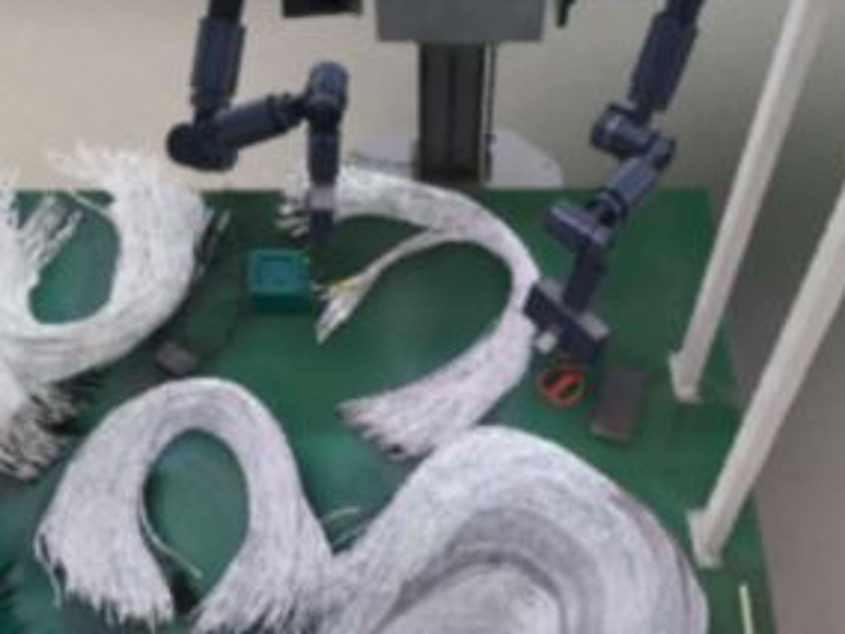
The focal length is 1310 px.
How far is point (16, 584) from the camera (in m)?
2.158
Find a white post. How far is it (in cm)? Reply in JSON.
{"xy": [715, 296], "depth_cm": 213.5}
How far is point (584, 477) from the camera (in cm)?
196.9
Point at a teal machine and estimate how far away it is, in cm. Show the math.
Location: (281, 278)
Endpoints: (249, 282), (356, 282)
Size in pixels = 356 - 249 = 107 px
True size ≈ 19.6 cm
Depth = focal length · true size / size in pixels = 1310 · 19.6 / 107 = 240.0 cm
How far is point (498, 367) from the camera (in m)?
2.368
